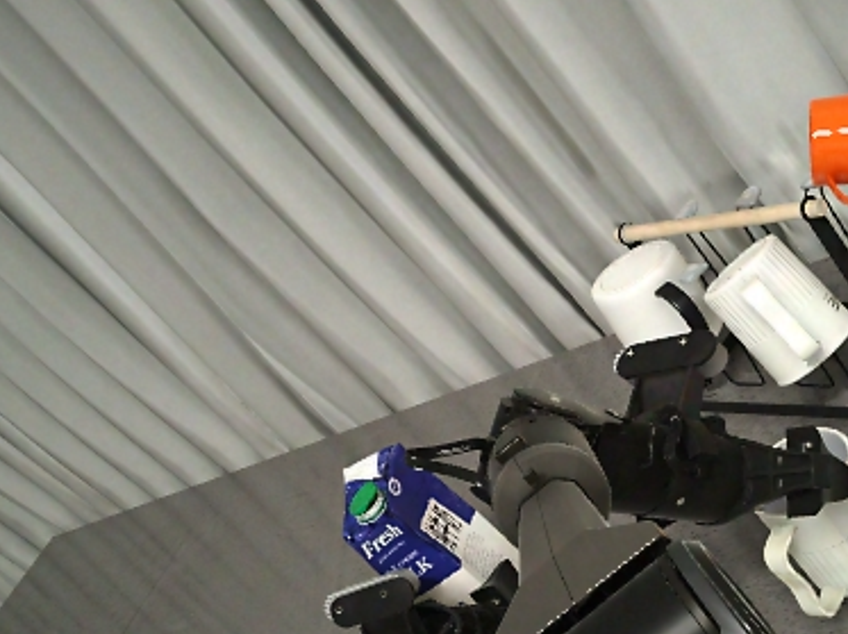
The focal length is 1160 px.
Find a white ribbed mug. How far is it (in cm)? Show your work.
Pixel: (762, 296)
Edges: (732, 262), (824, 359)
Size in pixels = √((824 - 732)² + (359 - 262)²) = 134 px
Physical size ≈ 10.9 cm
Depth = focal length · physical size / size in pixels = 1160 · 10.9 / 134 = 94.4 cm
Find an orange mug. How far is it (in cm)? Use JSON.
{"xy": [837, 139], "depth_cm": 84.0}
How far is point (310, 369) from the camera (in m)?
1.579
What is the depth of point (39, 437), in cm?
188.1
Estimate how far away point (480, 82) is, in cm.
113.8
